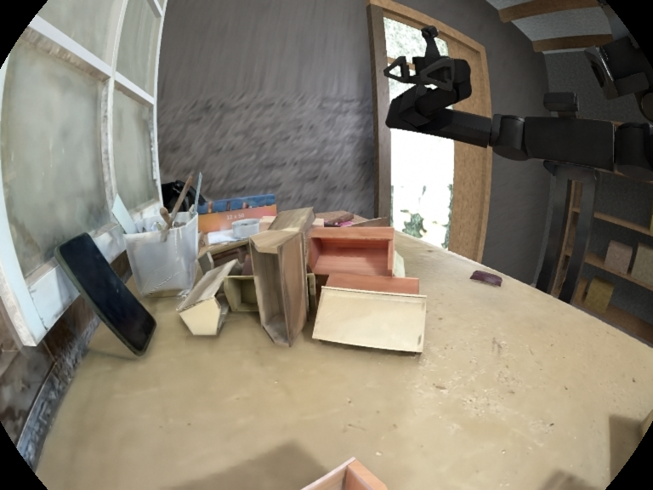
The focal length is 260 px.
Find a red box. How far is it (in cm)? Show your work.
Location: (352, 242)
Edge pixels: (307, 251), (394, 251)
Span in the image = 394 - 307 = 87 px
Physical span: about 12.2 cm
Depth = focal length * physical span / span in the image = 260 * 12.2 / 87 = 36.5 cm
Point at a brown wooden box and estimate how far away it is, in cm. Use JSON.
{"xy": [282, 276], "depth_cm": 24.7}
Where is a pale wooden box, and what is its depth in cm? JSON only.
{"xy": [361, 322], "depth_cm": 26.8}
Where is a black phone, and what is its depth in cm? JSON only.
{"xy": [105, 298], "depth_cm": 21.8}
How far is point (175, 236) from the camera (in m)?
0.35
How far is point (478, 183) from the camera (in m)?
1.40
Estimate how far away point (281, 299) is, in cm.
32.7
